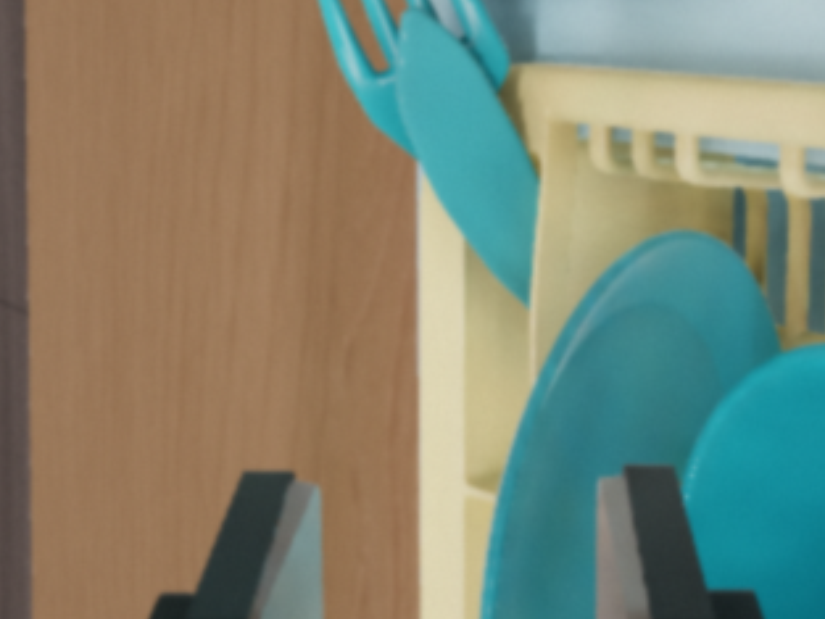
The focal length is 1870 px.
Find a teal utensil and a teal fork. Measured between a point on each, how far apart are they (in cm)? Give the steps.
Teal utensil: pixel (462, 175), depth: about 29.0 cm
Teal fork: pixel (343, 38), depth: about 28.6 cm
Difference across the image: about 2.7 cm
Depth difference = 29.0 - 28.6 = 0.4 cm
Total distance = sqrt(difference across the image^2 + depth difference^2) = sqrt(2.7^2 + 0.4^2) = 2.7 cm
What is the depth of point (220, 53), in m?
0.541
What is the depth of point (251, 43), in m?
0.529
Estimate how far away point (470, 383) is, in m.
0.312
